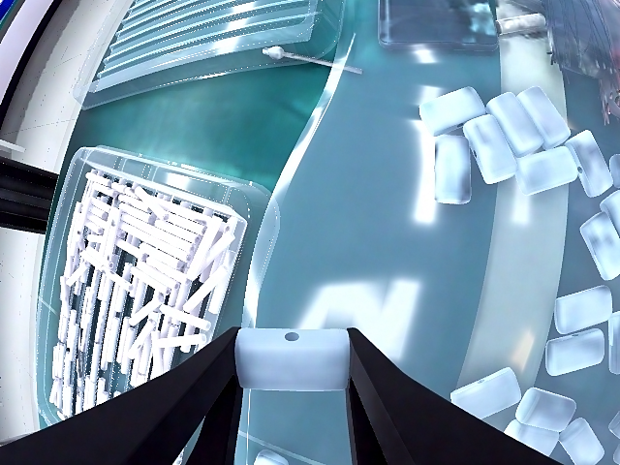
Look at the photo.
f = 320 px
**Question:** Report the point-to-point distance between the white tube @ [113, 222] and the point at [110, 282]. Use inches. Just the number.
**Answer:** 1.9

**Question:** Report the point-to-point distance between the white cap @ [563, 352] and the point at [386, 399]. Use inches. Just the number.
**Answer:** 5.1

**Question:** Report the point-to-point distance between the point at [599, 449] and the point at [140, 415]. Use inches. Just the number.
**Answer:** 8.2

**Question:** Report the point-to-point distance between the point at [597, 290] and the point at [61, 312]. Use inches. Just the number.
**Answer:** 15.7

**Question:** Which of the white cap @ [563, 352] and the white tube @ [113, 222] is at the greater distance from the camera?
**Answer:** white tube

